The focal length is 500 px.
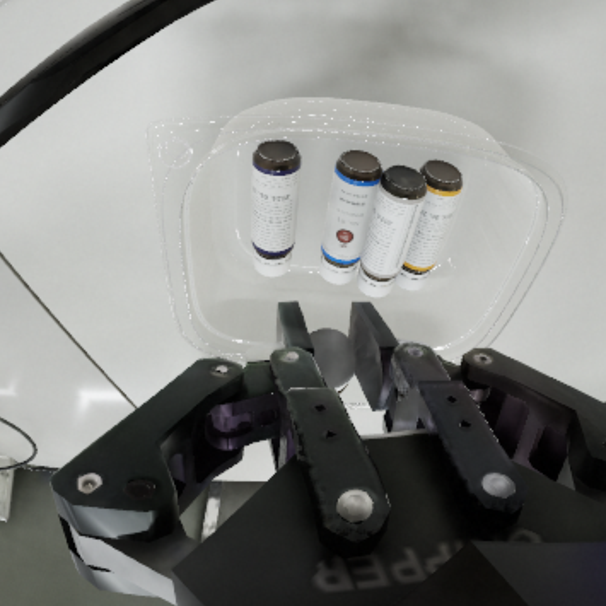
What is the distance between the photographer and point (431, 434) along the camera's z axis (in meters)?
0.099

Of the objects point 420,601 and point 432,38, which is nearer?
point 420,601

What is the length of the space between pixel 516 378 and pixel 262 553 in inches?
3.16

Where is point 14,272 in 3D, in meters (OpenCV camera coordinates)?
(-0.221, -0.024, 0.337)

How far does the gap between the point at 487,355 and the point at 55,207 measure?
26.8cm

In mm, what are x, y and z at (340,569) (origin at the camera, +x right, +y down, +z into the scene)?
(7, 40, 69)

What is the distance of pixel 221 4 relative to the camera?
18.8 cm

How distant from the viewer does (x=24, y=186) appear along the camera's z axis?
0.884 ft

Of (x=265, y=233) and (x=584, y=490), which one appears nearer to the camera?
(x=584, y=490)

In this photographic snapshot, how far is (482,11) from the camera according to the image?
7.29 inches

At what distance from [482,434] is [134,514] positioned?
66mm

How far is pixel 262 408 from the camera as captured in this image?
0.401ft

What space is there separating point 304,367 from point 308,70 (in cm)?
15.4

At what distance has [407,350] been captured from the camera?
13.3 cm

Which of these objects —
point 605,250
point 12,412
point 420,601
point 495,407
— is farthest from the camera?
point 12,412

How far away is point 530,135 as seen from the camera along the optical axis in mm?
233

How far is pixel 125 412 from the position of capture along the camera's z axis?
51.2 cm
